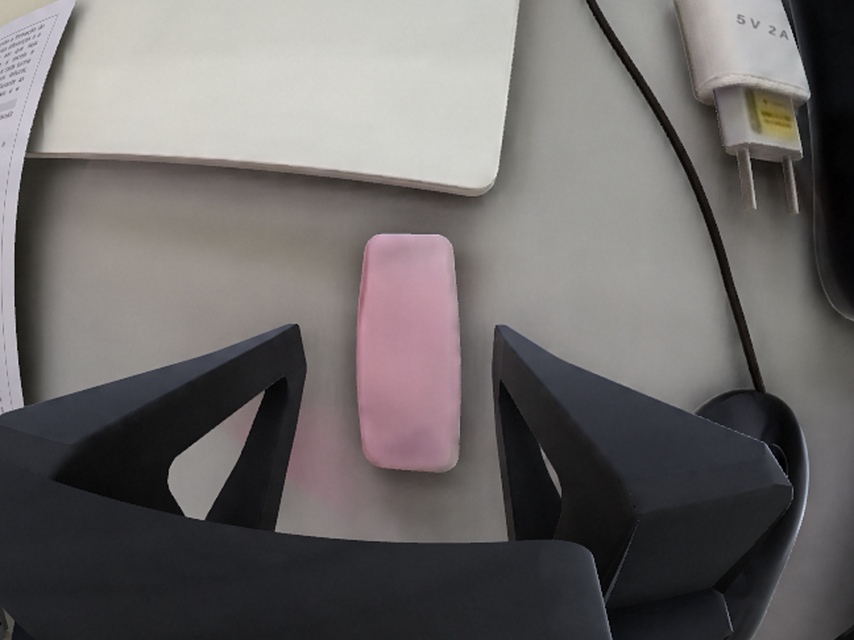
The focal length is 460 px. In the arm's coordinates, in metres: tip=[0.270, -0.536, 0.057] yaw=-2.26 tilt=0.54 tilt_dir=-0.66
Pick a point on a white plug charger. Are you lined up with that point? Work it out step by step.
White plug charger: pixel (755, 75)
Going straight down, the gripper lands at: (402, 343)
Offset right in the picture ≈ 0.107 m
Offset up in the picture ≈ 0.078 m
Picture right, in the arm's axes = (cos(yaw), sin(yaw)) = (cos(-2.26), sin(-2.26)) = (-0.636, -0.772)
Picture up, in the arm's axes = (-sin(yaw), cos(yaw)) = (0.772, -0.636)
Move = offset right × picture right + offset up × picture up = 0.107 × (-0.636, -0.772) + 0.078 × (0.772, -0.636) = (-0.008, -0.132) m
Target = tip + move = (0.270, -0.536) + (-0.008, -0.132) = (0.262, -0.668) m
Distance to move = √((-0.008)² + (-0.132)²) = 0.132 m
Lined up (within 0.02 m)? 0.132 ≥ 0.02, so no
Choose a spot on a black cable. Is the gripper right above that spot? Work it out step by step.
Black cable: pixel (675, 145)
Going straight down, the gripper lands at: (402, 343)
Offset right in the picture ≈ 0.085 m
Offset up in the picture ≈ 0.060 m
Picture right, in the arm's axes = (cos(yaw), sin(yaw)) = (cos(-2.26), sin(-2.26)) = (-0.636, -0.772)
Picture up, in the arm's axes = (-sin(yaw), cos(yaw)) = (0.772, -0.636)
Move = offset right × picture right + offset up × picture up = 0.085 × (-0.636, -0.772) + 0.060 × (0.772, -0.636) = (-0.008, -0.104) m
Target = tip + move = (0.270, -0.536) + (-0.008, -0.104) = (0.262, -0.640) m
Distance to move = √((-0.008)² + (-0.104)²) = 0.104 m
Lined up (within 0.02 m)? 0.104 ≥ 0.02, so no
